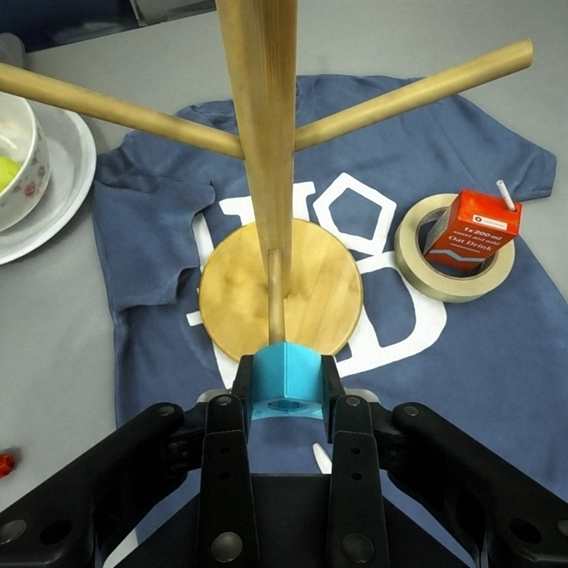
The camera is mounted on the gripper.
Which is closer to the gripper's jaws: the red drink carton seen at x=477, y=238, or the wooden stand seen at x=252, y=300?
wooden stand
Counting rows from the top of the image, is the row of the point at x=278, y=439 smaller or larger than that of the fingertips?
larger
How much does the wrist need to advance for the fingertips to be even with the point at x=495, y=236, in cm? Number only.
14.1
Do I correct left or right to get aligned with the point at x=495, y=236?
right
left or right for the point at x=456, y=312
right
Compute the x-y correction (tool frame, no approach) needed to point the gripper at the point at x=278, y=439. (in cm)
left: 0.6 / down: 12.8
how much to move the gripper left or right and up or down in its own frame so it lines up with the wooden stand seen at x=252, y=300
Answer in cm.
left: 3.3 / down: 1.5
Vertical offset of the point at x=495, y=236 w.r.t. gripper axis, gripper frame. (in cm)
up: 5.2
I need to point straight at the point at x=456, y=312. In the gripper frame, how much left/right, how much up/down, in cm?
right: 16.9 / down: 2.7
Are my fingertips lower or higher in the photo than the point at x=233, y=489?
higher
